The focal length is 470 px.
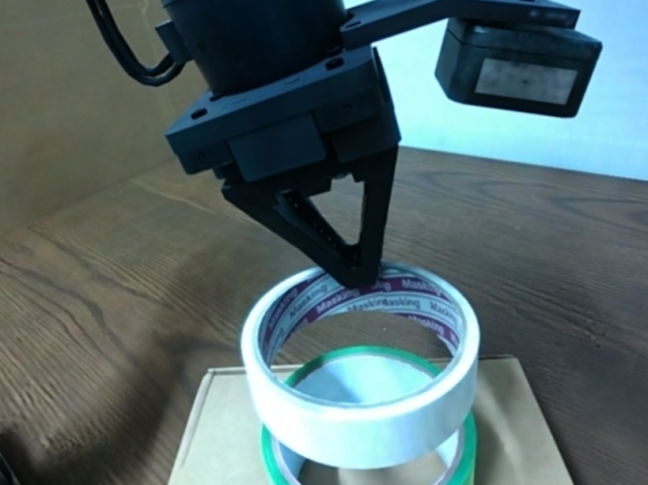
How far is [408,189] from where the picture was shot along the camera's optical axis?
0.725m

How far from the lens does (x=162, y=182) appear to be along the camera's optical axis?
882 millimetres

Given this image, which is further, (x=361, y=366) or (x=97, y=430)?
(x=97, y=430)

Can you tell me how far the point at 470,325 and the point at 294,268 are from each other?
1.353ft

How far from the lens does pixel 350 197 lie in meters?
0.727

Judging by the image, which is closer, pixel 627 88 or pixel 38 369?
pixel 38 369

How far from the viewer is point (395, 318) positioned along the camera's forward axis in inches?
18.79

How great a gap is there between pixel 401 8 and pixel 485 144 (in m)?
0.687

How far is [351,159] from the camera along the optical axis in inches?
5.69

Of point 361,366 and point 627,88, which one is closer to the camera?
point 361,366

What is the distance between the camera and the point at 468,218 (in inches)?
24.72

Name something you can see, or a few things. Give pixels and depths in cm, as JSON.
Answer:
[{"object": "white tape roll", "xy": [331, 426], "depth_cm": 14.8}]

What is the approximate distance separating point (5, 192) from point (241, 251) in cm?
44.4

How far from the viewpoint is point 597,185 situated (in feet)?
2.169

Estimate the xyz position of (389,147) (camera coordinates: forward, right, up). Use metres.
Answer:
(0.142, 0.020, 0.029)

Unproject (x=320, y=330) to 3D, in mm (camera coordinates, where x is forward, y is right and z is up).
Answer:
(475, -4, -89)

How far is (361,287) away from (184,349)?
0.312 metres

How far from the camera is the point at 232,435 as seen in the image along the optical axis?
260mm
